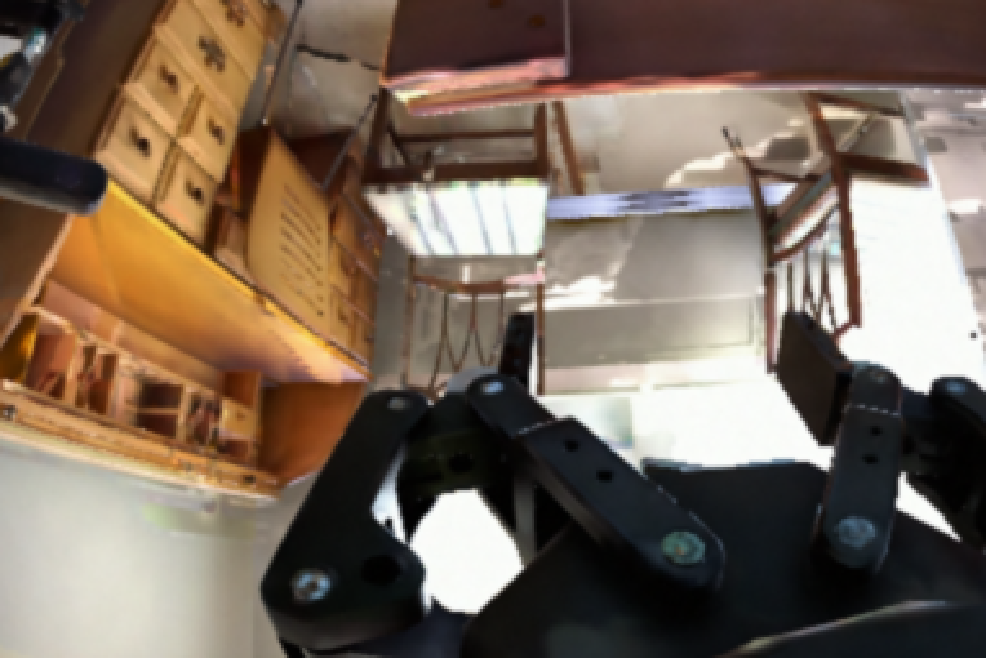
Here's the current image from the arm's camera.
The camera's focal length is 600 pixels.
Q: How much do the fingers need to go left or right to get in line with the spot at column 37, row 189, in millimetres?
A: Left by 334 millimetres.
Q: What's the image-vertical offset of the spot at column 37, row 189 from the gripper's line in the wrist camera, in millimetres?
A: Up by 37 millimetres.
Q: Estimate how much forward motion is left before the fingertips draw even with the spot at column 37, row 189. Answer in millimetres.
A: 108 millimetres.
